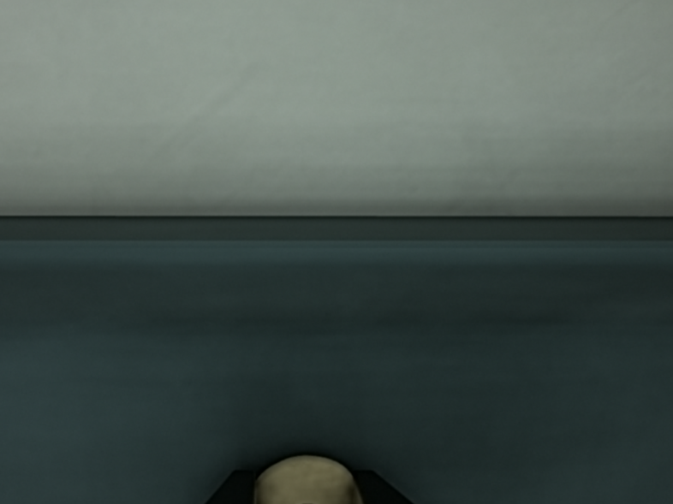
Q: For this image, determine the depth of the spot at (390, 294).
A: 4.4 in.
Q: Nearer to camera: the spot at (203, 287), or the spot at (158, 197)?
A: The spot at (203, 287).
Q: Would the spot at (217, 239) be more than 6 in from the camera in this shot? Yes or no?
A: No.
